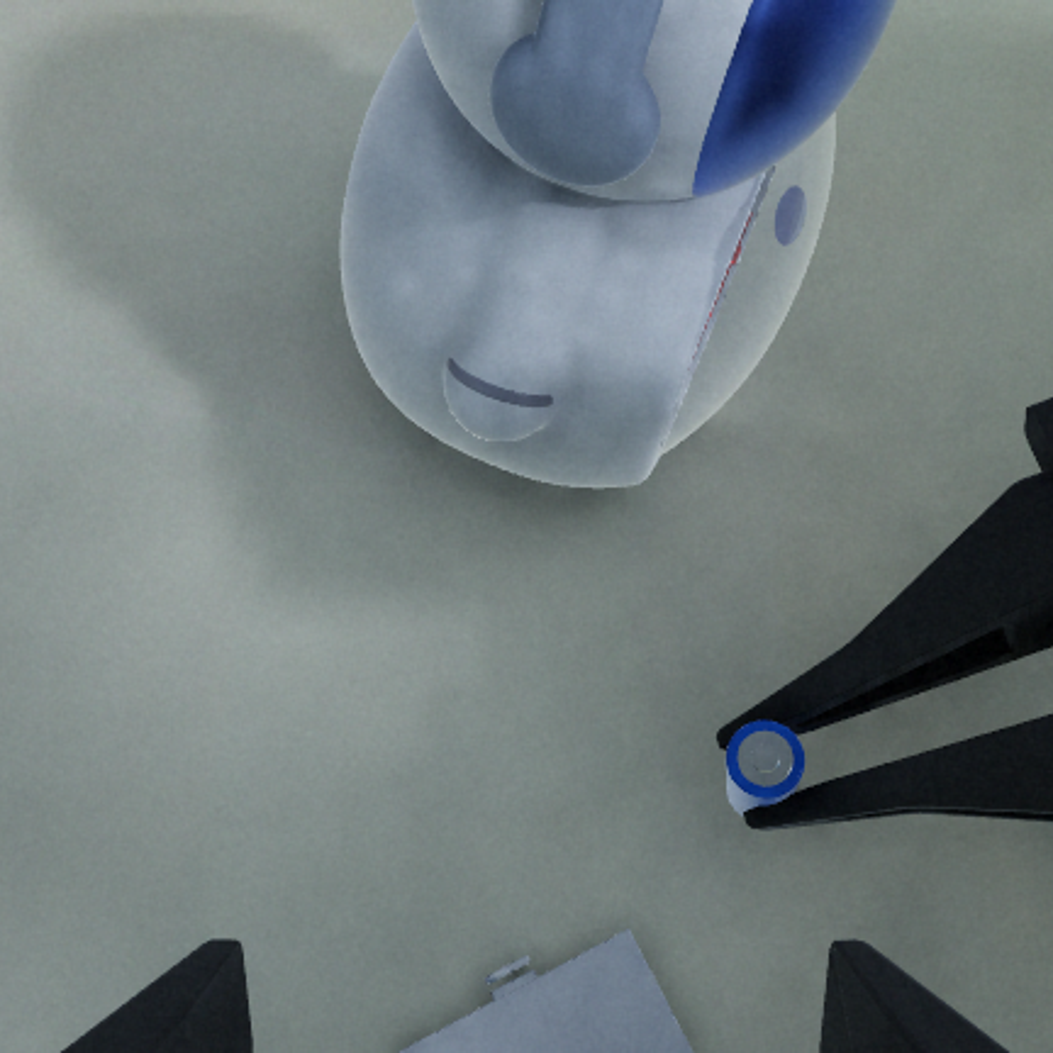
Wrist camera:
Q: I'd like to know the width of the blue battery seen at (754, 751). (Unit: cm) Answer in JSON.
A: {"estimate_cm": 1.4}
